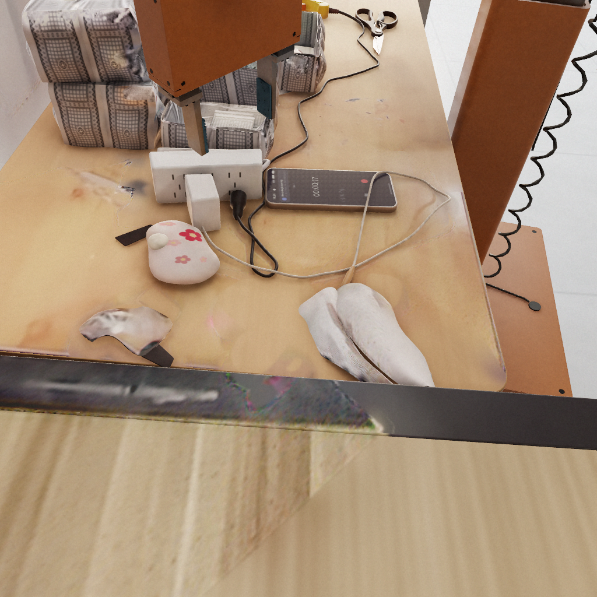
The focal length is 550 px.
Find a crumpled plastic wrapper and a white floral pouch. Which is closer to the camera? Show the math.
Crumpled plastic wrapper: at (142, 339), depth ≈ 52.4 cm
White floral pouch: at (167, 245), depth ≈ 58.1 cm
Comparison: 52.4 < 58.1
Closer to the camera: crumpled plastic wrapper
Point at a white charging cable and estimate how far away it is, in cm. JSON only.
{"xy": [351, 269], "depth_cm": 60.5}
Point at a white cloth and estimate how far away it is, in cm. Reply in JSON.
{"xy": [325, 307], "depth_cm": 55.6}
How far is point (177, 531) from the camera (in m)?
0.387
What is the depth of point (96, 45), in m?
0.656
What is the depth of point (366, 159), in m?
0.771
